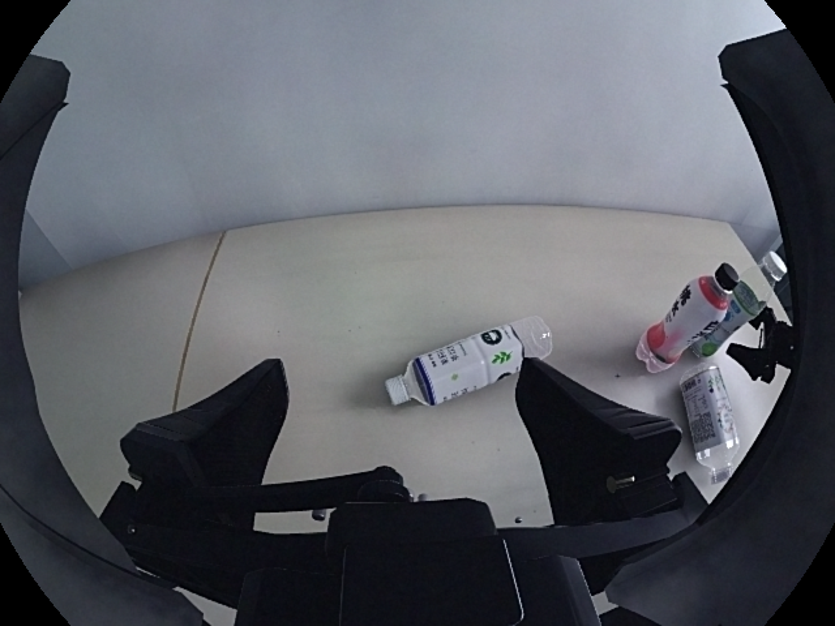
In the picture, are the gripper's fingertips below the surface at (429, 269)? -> yes
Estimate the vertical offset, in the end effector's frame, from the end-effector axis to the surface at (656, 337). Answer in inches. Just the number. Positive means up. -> -3.9
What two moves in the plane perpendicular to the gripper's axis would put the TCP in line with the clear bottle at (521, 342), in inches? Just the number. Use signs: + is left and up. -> -5.4, -4.0
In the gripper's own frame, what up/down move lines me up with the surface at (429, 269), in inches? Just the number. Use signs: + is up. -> -2.5
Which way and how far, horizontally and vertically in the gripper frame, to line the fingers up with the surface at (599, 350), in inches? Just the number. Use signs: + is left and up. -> -11.4, -5.6
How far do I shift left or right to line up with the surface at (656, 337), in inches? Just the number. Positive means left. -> -13.7
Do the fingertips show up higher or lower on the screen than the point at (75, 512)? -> higher
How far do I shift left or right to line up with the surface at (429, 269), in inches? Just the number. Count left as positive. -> -1.8
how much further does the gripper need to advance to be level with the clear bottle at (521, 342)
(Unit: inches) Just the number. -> 8.0
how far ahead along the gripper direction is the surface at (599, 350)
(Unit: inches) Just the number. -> 9.5
